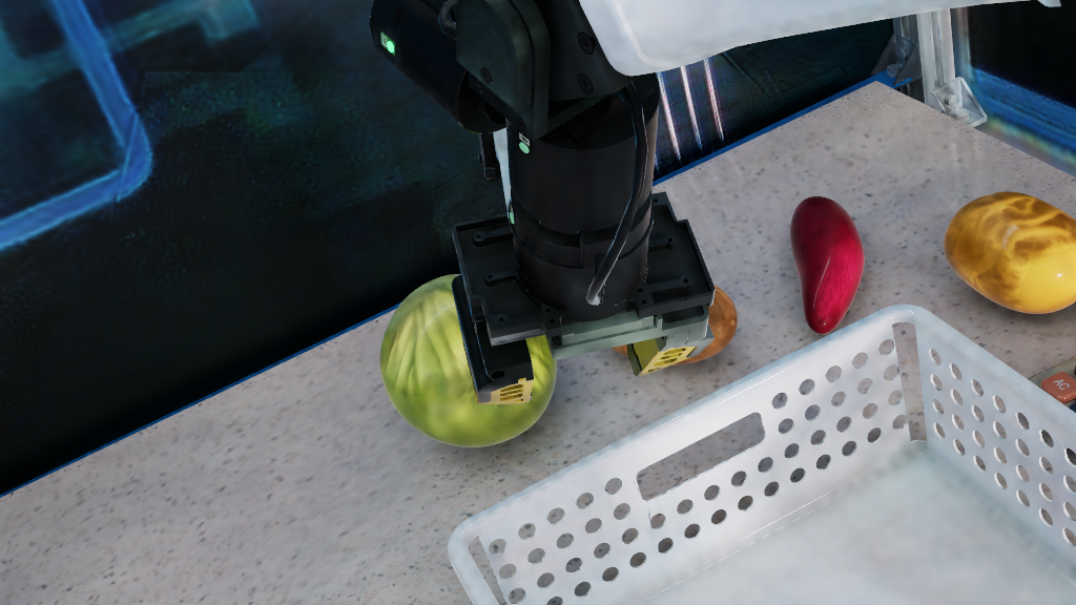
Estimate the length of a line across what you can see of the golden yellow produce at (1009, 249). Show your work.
Real size ~ 6.6 cm
Endpoints: (1009, 191), (1009, 308)
Size in pixels = 308 - 191 = 117 px
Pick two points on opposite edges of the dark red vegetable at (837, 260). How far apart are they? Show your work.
Real size ~ 4.0 cm
Endpoints: (796, 269), (864, 255)
Size in pixels = sqrt((864 - 796)**2 + (269 - 255)**2) = 69 px
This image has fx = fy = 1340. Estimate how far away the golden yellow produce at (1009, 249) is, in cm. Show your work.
Depth = focal length * real size / size in pixels = 1340 * 6.6 / 117 = 75.6 cm
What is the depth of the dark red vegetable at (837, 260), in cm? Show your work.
Depth = focal length * real size / size in pixels = 1340 * 4.0 / 69 = 77.7 cm
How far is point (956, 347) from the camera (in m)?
0.599
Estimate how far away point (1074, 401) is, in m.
0.650
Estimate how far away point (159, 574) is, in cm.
74.1
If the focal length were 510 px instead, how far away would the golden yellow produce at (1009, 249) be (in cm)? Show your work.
Depth = focal length * real size / size in pixels = 510 * 6.6 / 117 = 28.8 cm
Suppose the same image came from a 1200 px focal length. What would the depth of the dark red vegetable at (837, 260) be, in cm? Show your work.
Depth = focal length * real size / size in pixels = 1200 * 4.0 / 69 = 69.6 cm
